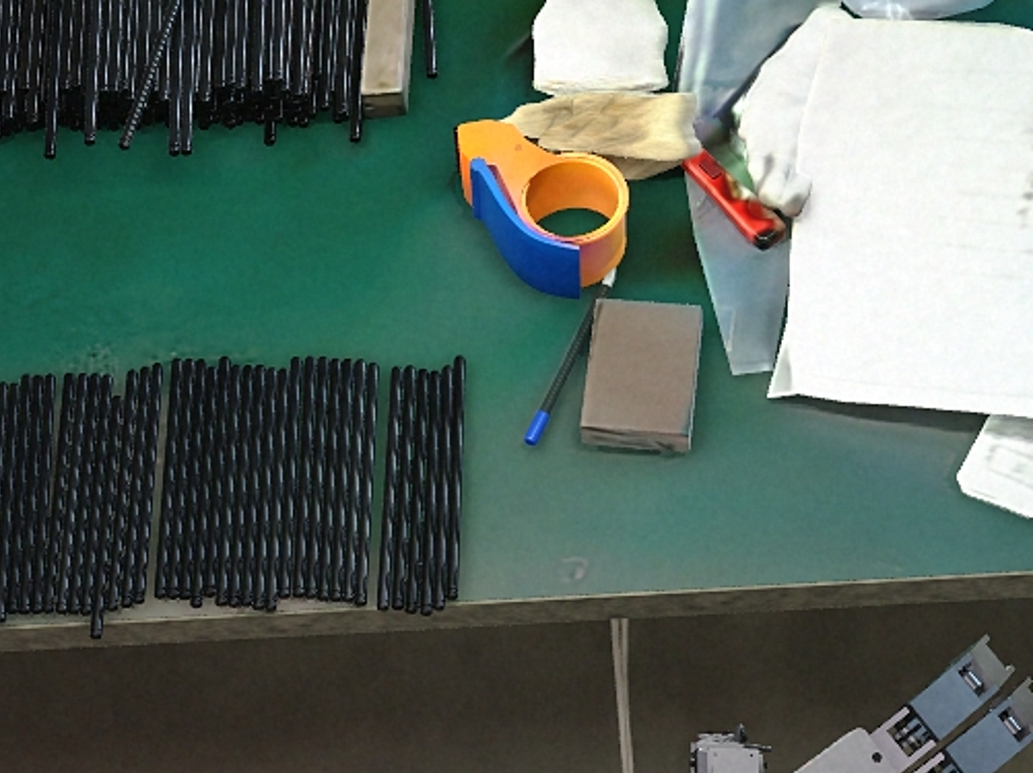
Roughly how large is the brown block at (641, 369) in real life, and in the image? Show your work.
Actual span ≈ 9.9 cm
Opposite edges: (634, 447), (648, 301)
Span in pixels = √((648 − 634)² + (447 − 301)²) = 147 px
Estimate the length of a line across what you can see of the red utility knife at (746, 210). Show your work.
Actual span ≈ 8.4 cm
Opposite edges: (693, 158), (778, 242)
Span in pixels = √((778 − 693)² + (242 − 158)²) = 120 px
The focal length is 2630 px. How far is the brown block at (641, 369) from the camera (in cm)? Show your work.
Distance = focal length × actual span ÷ span in pixels = 2630 × 9.9 ÷ 147 = 177.1 cm
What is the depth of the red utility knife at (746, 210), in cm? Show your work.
Distance = focal length × actual span ÷ span in pixels = 2630 × 8.4 ÷ 120 = 184.1 cm
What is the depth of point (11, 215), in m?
1.837
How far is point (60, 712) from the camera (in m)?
2.420
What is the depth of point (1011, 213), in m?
1.710
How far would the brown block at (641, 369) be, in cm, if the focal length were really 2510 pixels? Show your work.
Distance = focal length × actual span ÷ span in pixels = 2510 × 9.9 ÷ 147 = 169.0 cm
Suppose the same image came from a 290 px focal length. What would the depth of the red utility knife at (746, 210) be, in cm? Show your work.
Distance = focal length × actual span ÷ span in pixels = 290 × 8.4 ÷ 120 = 20.3 cm
